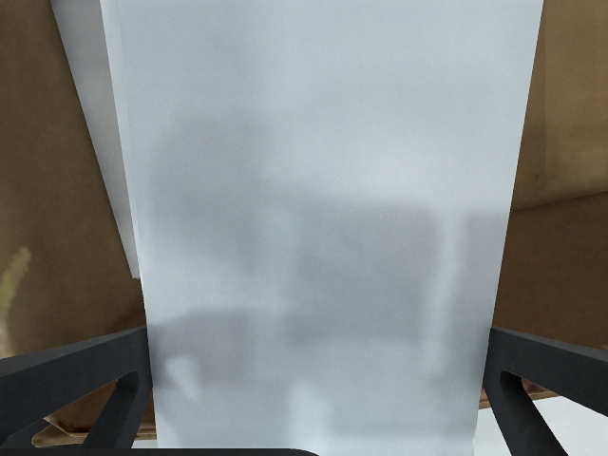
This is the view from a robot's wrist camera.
Prompt: Tell me the distance from the viewpoint to the point at (169, 15). Tell me briefly.
Response: I'd estimate 9 centimeters.

Prompt: Am I right that the point at (343, 48) is closer to the camera than the point at (545, 87), or not? Write 1 for yes and 0 for no.
Response: 1

Prompt: How far does the point at (256, 26) lie from the point of view of this shot? Tell me briefly.
Response: That's 9 centimeters.

Prompt: Could you check if the point at (433, 47) is closer to the camera than 5 centimeters? Write 1 for yes and 0 for no.
Response: 0

Prompt: Is it more than 20 centimeters from the camera to the point at (218, 101)? Write 1 for yes and 0 for no.
Response: 0

Prompt: Give an estimate of the distance between the point at (218, 101) and the point at (433, 47). Tell me briefly.
Response: They're about 5 centimeters apart.

